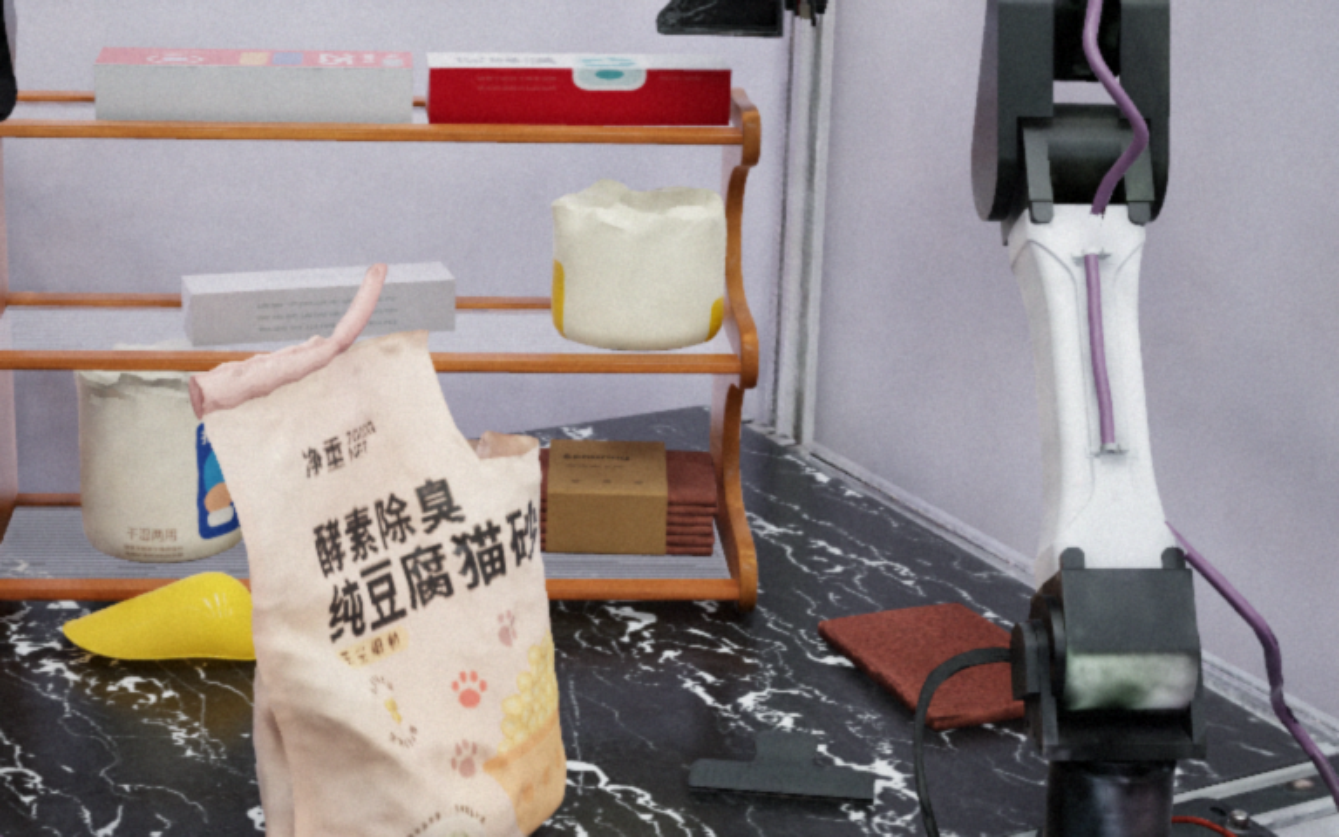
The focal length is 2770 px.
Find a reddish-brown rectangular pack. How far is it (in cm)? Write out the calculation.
Position in the image: (625, 504)
Opposite edges: (547, 496), (667, 498)
Span in pixels = √((667 − 547)² + (498 − 496)²) = 120 px
Real span ≈ 7.7 cm
Depth = focal length × real span / span in pixels = 2770 × 7.7 / 120 = 177.7 cm
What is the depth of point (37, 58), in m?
1.836
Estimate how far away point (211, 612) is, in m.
1.637
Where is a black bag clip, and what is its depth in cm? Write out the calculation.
Position in the image: (785, 776)
Opposite edges: (699, 758), (868, 771)
Span in pixels = √((868 − 699)² + (771 − 758)²) = 169 px
Real span ≈ 9.3 cm
Depth = focal length × real span / span in pixels = 2770 × 9.3 / 169 = 152.4 cm
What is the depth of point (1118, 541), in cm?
136.5
